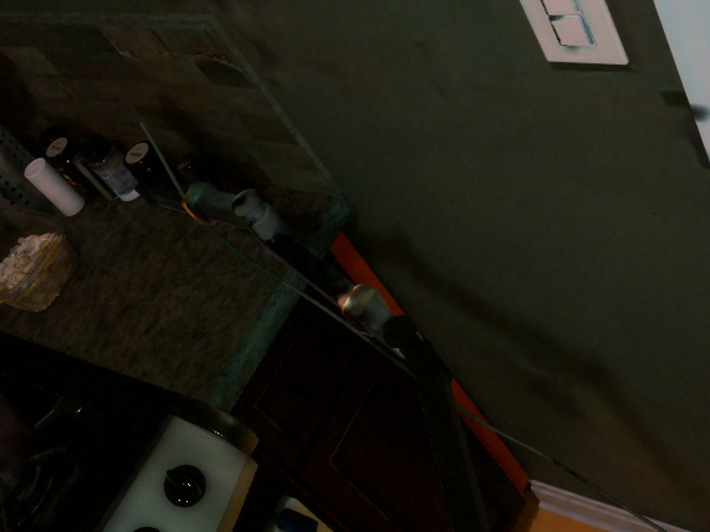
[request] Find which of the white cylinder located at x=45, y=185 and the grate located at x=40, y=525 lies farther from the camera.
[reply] The white cylinder.
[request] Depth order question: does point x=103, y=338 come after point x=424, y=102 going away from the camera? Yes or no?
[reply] Yes.
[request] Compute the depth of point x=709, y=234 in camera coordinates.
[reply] 1.02 meters.
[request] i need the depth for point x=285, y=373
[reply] 1.35 meters.
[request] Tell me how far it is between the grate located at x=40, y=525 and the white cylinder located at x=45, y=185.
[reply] 0.54 meters.
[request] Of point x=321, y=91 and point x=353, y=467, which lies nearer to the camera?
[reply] Point x=321, y=91.
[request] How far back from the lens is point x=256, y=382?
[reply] 1.31 meters.
